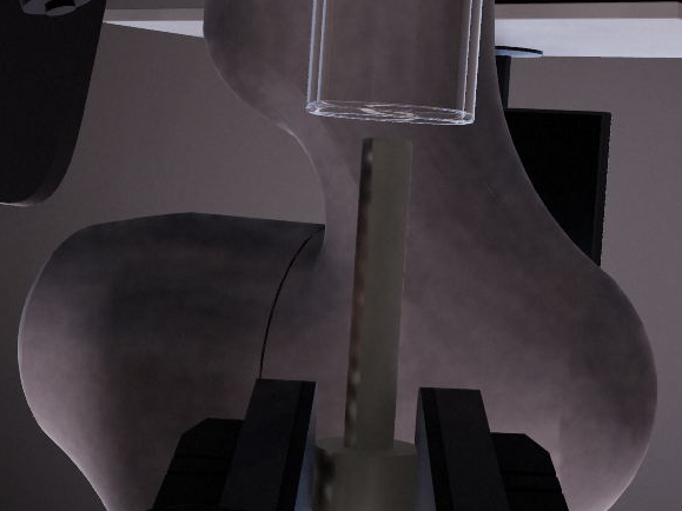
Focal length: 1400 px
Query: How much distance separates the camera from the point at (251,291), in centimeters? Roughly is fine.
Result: 51
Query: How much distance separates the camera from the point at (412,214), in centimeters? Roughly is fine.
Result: 48
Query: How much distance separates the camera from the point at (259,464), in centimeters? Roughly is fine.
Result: 13
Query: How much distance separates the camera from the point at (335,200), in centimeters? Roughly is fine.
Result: 49
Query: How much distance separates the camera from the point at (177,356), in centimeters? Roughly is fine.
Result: 51
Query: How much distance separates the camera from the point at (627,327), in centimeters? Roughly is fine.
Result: 49
